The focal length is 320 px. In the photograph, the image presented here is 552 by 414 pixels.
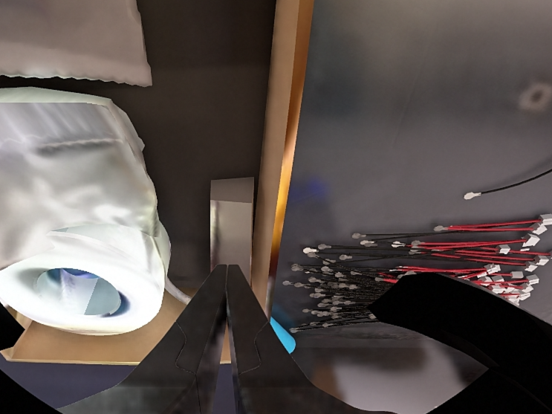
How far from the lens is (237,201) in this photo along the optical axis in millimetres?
121

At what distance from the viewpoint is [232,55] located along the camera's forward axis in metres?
0.10

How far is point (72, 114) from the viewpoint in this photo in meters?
0.09

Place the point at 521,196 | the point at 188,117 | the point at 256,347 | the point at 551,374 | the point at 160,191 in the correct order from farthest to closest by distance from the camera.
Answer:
the point at 521,196
the point at 160,191
the point at 188,117
the point at 256,347
the point at 551,374

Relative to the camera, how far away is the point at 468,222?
7.22 inches

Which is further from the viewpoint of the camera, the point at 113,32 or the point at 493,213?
the point at 493,213

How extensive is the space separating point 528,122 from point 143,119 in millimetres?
157

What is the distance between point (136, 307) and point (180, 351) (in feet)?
0.23

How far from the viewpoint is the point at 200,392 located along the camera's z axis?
7.9cm

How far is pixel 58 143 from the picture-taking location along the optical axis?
0.09 m

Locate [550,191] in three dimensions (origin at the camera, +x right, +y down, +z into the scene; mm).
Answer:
(133, -8, 172)

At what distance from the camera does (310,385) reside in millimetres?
71

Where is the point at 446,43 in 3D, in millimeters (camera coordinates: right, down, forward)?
(61, -59, 122)

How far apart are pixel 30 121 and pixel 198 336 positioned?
0.08 metres

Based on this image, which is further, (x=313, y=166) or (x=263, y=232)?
(x=313, y=166)

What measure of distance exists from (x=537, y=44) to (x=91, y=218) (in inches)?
6.69

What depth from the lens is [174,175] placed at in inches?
5.09

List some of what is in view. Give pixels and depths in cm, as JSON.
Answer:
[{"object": "white roll", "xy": [101, 273], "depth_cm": 11.6}, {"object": "translucent plastic bag", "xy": [60, 149], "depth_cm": 8.9}]
